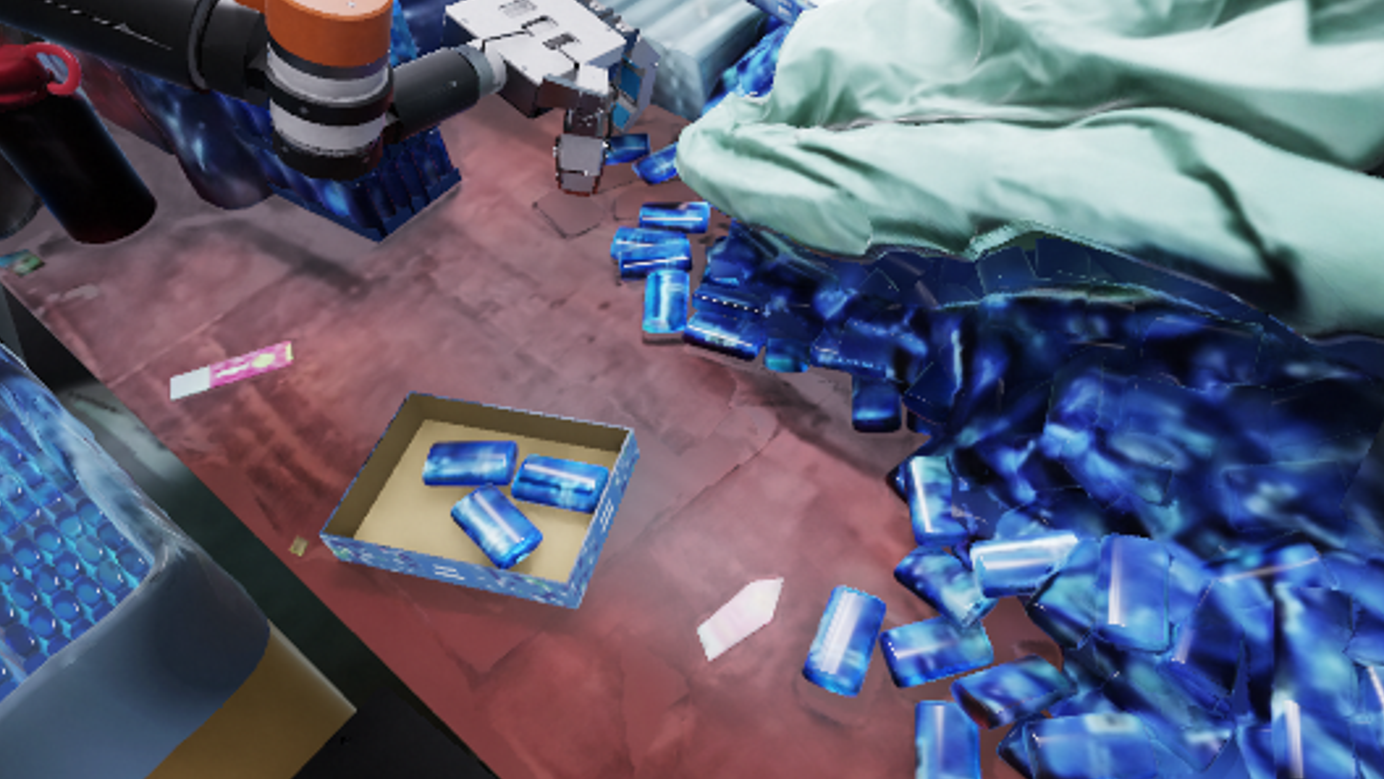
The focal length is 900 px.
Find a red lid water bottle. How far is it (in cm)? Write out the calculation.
Location: (106, 205)
Edges: (34, 192), (109, 131)
Size in pixels = sqrt((109 - 34)^2 + (192 - 131)^2) = 97 px
Actual size ≈ 8.3 cm
Distance = focal length * actual size / size in pixels = 900 * 8.3 / 97 = 77.0 cm
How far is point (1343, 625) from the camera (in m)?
0.462
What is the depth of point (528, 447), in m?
0.677
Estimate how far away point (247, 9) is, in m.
0.539
